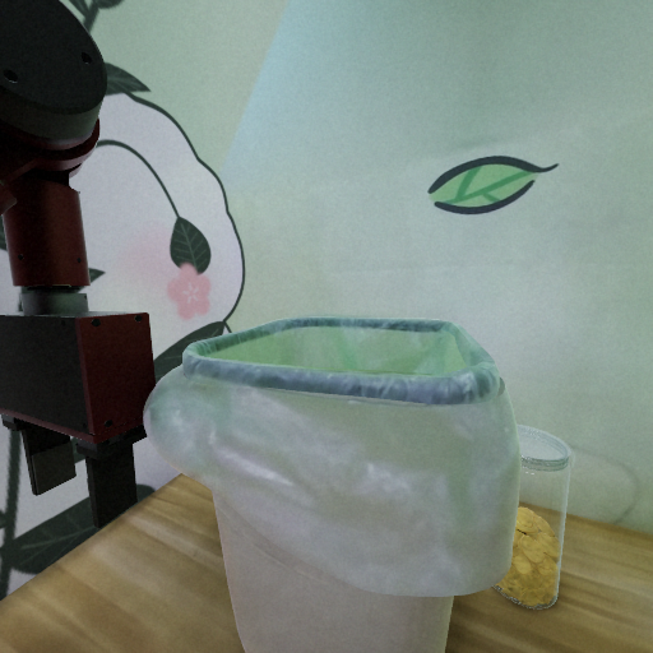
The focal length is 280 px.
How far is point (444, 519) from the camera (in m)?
0.12
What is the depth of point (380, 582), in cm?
11.9
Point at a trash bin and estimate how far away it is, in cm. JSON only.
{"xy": [422, 443], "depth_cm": 13.1}
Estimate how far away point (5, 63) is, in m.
0.12
